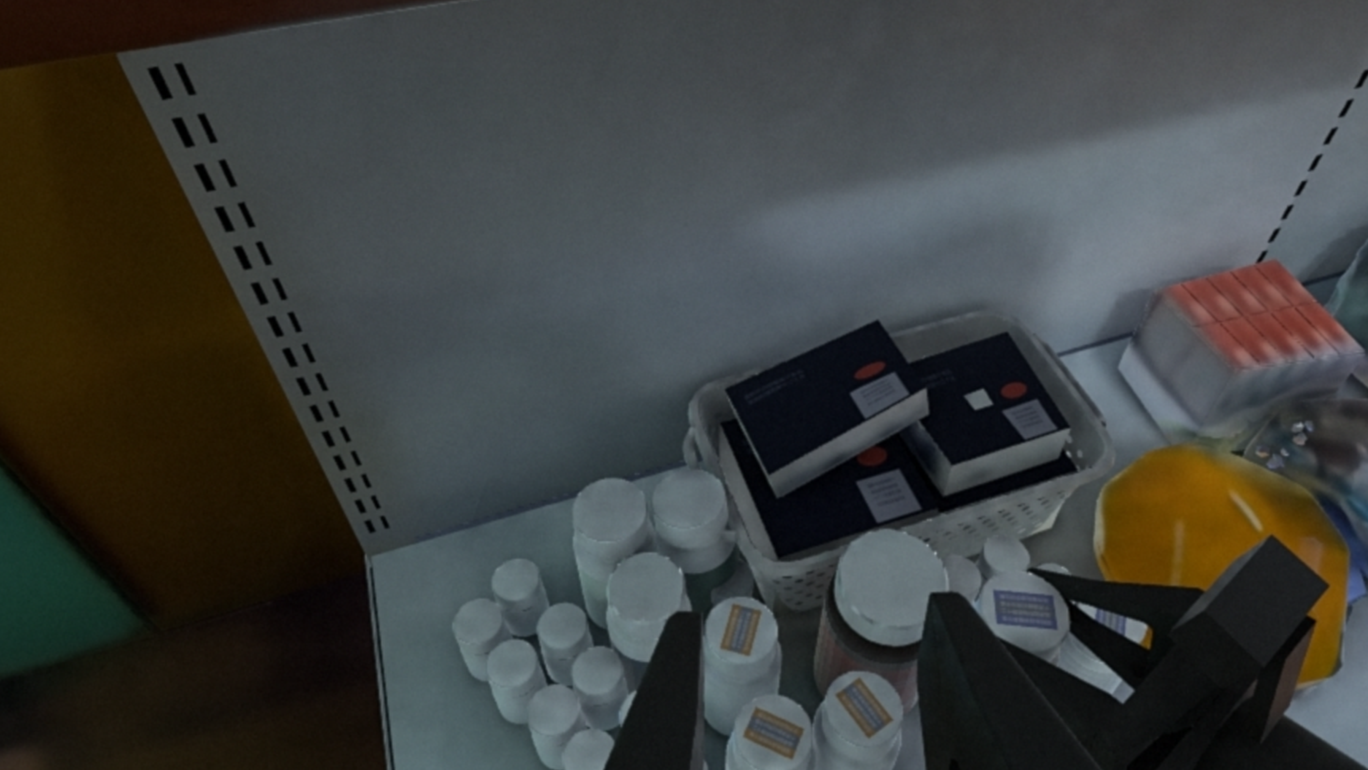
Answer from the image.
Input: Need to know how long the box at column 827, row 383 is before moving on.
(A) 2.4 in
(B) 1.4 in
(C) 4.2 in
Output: (C)
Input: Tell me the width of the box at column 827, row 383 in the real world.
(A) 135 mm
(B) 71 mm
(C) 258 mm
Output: (B)
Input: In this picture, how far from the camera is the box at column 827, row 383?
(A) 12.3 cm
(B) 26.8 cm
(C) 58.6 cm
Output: (C)
